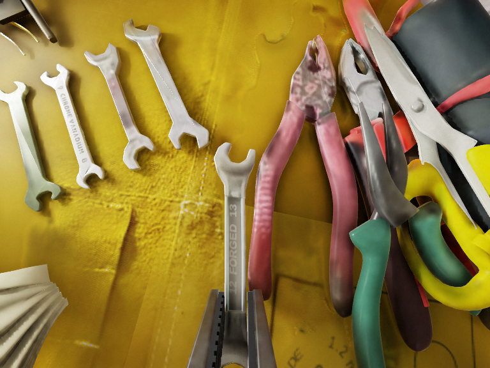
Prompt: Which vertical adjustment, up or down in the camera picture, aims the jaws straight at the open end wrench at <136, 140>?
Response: up

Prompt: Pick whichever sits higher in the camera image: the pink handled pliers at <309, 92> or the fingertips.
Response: the pink handled pliers at <309, 92>

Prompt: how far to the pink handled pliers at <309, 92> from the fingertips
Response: ~0.168 meters

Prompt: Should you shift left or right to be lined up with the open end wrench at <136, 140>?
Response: left

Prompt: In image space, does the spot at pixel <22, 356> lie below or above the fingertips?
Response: below

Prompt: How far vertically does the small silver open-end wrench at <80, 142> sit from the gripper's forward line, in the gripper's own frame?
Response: up by 0.086 meters

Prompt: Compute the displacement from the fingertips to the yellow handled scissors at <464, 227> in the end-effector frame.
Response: right by 0.136 meters, up by 0.039 meters and forward by 0.021 meters

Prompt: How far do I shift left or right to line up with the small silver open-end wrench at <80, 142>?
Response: left by 0.126 meters

